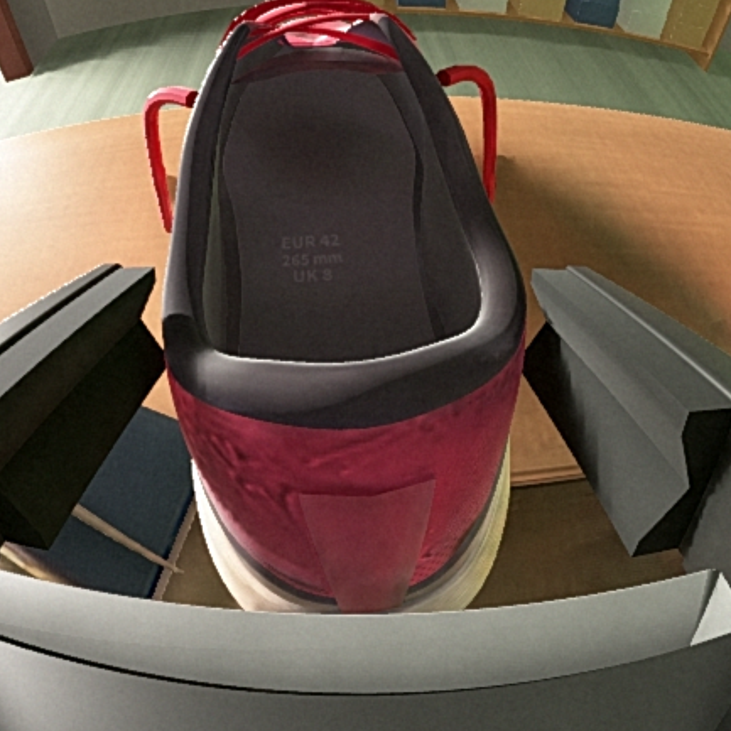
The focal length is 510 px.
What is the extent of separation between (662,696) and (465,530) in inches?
3.16

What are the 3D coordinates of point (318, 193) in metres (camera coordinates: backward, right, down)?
(-0.200, -0.019, -0.071)

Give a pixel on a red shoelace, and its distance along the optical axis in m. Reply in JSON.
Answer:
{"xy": [152, 115], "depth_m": 0.135}

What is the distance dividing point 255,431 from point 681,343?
0.06 meters

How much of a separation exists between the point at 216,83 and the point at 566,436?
107 millimetres

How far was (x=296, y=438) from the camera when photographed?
6.5 cm

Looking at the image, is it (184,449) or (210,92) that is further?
(184,449)

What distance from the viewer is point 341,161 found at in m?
0.21

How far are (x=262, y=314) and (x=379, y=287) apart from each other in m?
0.04

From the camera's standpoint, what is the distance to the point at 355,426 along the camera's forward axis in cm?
6.2

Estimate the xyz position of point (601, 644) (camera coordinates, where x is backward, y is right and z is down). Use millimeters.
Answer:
(-24, 13, 16)

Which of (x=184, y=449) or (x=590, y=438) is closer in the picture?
(x=590, y=438)

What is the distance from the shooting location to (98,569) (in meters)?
0.15

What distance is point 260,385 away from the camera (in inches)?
2.51

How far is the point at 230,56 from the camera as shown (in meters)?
0.10

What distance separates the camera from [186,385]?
0.252ft

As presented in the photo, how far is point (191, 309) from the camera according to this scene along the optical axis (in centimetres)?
9.6

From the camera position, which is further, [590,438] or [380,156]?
[380,156]
